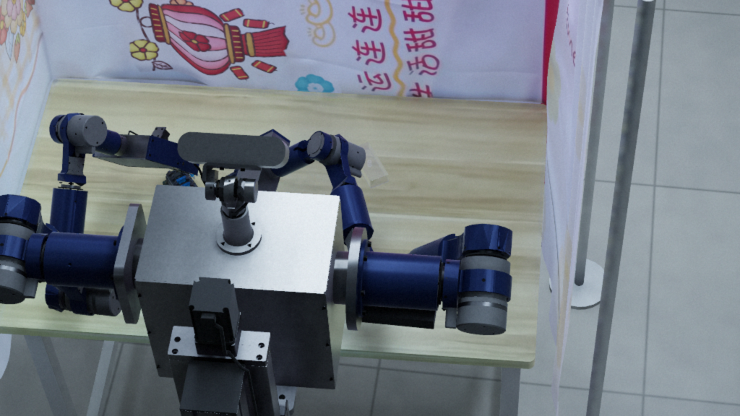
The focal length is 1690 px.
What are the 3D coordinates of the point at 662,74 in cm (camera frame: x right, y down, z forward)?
(75.5, -34.4, 436.5)

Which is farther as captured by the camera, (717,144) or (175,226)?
(717,144)

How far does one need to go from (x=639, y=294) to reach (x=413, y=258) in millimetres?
1553

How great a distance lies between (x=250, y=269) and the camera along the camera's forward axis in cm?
245.2

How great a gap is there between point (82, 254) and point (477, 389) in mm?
1480

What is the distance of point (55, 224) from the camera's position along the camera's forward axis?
113.63 inches

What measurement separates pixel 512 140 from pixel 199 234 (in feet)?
3.182

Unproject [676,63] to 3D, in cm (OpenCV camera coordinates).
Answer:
(79.4, -37.4, 438.6)

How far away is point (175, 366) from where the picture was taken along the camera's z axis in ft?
7.864

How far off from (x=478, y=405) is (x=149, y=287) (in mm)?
1484

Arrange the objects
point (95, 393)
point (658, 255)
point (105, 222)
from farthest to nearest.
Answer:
point (658, 255)
point (95, 393)
point (105, 222)

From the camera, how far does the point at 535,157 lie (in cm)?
326.0

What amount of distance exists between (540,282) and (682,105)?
2.179ft

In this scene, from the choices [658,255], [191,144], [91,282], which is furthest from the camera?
[658,255]

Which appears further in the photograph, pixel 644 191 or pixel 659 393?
pixel 644 191

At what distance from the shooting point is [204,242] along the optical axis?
8.153 feet

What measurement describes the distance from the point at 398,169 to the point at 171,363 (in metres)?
0.973

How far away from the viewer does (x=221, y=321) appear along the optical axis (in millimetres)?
2297

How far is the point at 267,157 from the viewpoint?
2.376m

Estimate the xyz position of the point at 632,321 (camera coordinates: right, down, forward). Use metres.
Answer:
(0.608, 0.262, 3.911)

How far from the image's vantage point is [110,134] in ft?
9.809

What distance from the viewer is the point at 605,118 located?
14.055 feet

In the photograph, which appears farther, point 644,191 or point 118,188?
point 644,191
